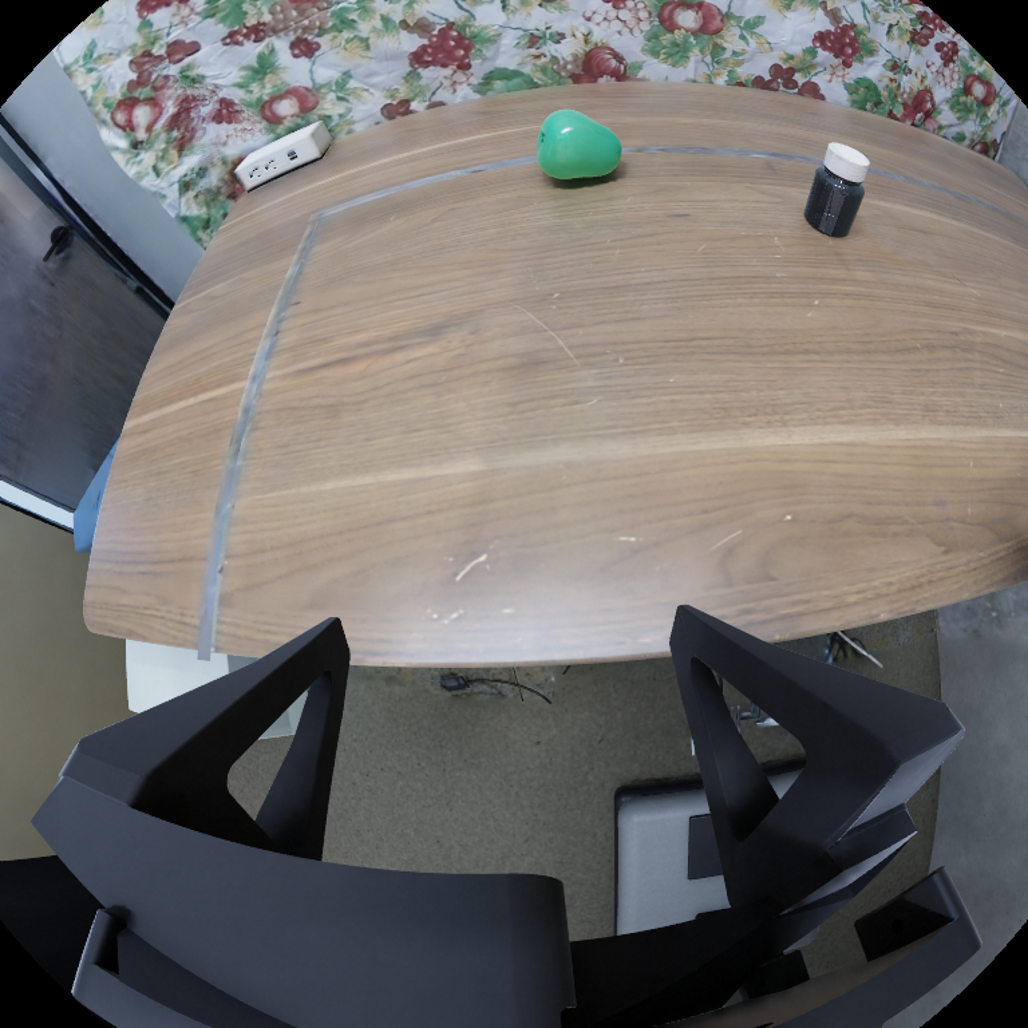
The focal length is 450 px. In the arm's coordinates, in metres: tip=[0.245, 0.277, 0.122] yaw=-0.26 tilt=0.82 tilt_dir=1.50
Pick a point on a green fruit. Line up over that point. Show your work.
Green fruit: pixel (572, 157)
Going straight down, the gripper lands at: (550, 648)
Gap right in the image ≈ 0.054 m
Gap up in the image ≈ 0.370 m
Image right, in the arm's axes = (cos(yaw), sin(yaw)) = (cos(-0.26), sin(-0.26)) = (0.966, -0.257)
Image up, in the arm's axes = (-sin(yaw), cos(yaw)) = (0.257, 0.966)
Move = gap right · image right + gap up · image up = 0.054 · (0.966, -0.257) + 0.370 · (0.257, 0.966) = (0.147, 0.344) m
New position = tip + move = (0.245, 0.277) + (0.147, 0.344) = (0.392, 0.621) m
Length of the move = √(0.147² + 0.344²) = 0.374 m
Lined up already (within 0.02 m)? 0.374 ≥ 0.02, so no
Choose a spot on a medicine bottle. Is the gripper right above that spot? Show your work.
Medicine bottle: pixel (835, 200)
Going straight down, the gripper lands at: (550, 648)
Gap right in the image ≈ 0.268 m
Gap up in the image ≈ 0.301 m
Image right, in the arm's axes = (cos(yaw), sin(yaw)) = (cos(-0.26), sin(-0.26)) = (0.966, -0.257)
Image up, in the arm's axes = (-sin(yaw), cos(yaw)) = (0.257, 0.966)
Move = gap right · image right + gap up · image up = 0.268 · (0.966, -0.257) + 0.301 · (0.257, 0.966) = (0.336, 0.222) m
New position = tip + move = (0.245, 0.277) + (0.336, 0.222) = (0.581, 0.499) m
Length of the move = √(0.336² + 0.222²) = 0.403 m
Lined up (within 0.02 m)? 0.403 ≥ 0.02, so no
